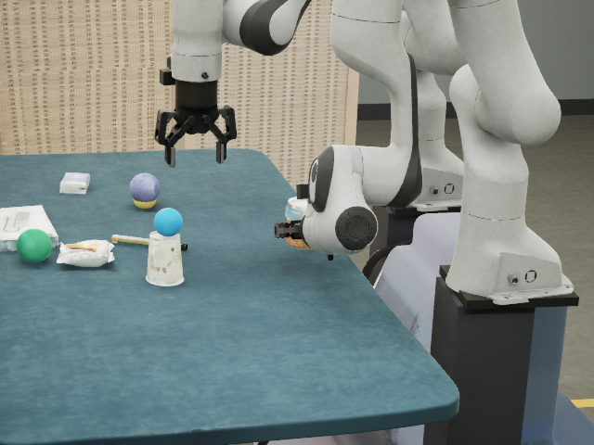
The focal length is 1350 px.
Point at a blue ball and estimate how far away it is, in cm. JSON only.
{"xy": [163, 220], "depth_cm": 232.2}
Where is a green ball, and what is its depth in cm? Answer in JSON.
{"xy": [35, 247], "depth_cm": 239.6}
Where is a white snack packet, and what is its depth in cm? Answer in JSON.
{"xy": [76, 257], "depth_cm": 239.8}
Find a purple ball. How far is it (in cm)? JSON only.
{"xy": [138, 191], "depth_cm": 270.8}
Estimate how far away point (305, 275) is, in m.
2.422
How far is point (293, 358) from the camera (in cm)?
208.5
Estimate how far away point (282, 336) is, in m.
2.164
